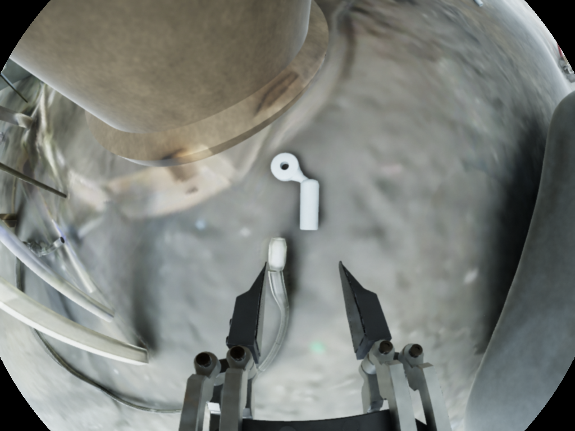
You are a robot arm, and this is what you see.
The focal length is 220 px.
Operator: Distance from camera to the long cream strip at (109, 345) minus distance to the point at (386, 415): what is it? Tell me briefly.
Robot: That's about 96 millimetres.
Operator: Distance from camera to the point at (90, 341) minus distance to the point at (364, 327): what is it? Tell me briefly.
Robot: That's about 40 millimetres.
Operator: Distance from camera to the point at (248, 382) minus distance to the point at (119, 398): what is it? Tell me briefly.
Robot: That's about -98 millimetres.
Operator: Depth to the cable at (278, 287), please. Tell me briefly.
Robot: It's about 165 millimetres away.
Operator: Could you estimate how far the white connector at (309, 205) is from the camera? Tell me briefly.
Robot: Close to 168 millimetres.
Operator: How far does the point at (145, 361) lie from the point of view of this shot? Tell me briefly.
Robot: That's 180 millimetres.
